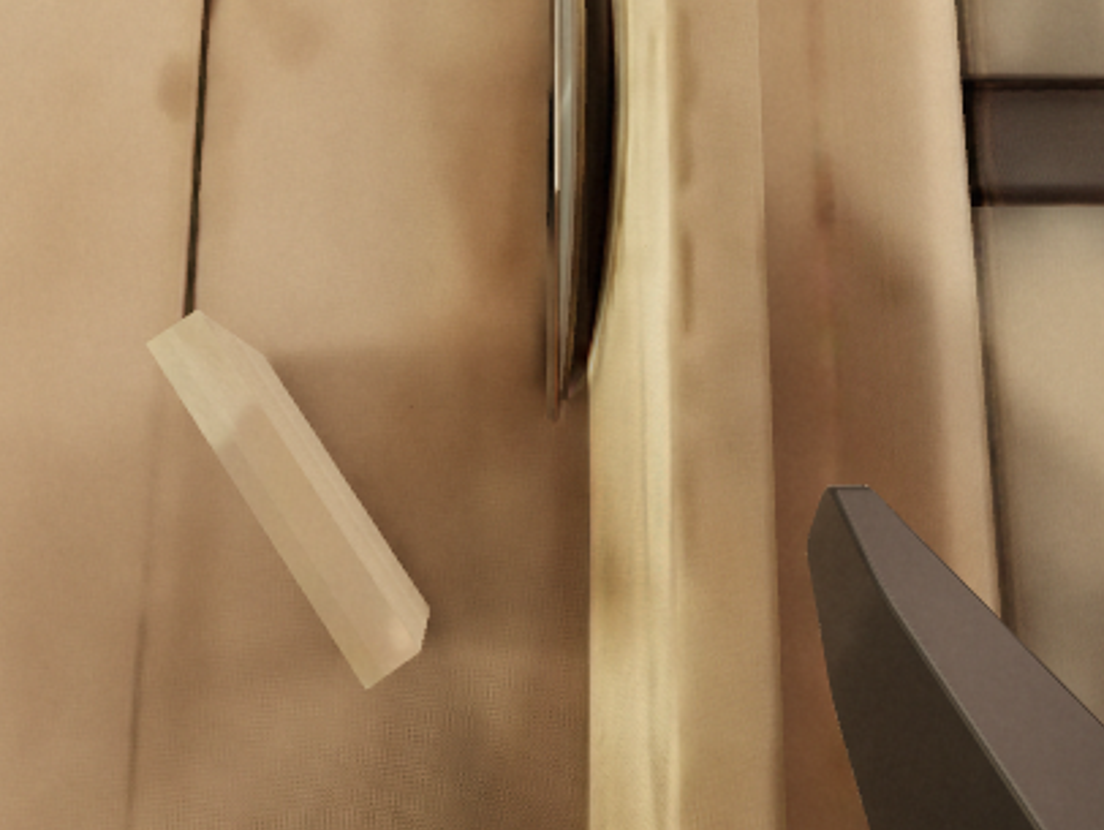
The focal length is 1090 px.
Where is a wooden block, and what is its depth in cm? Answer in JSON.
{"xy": [352, 583], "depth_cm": 27.2}
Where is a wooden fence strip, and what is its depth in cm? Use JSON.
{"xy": [670, 131], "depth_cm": 31.0}
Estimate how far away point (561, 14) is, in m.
0.403
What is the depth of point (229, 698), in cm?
36.1
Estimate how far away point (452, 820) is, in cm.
35.3
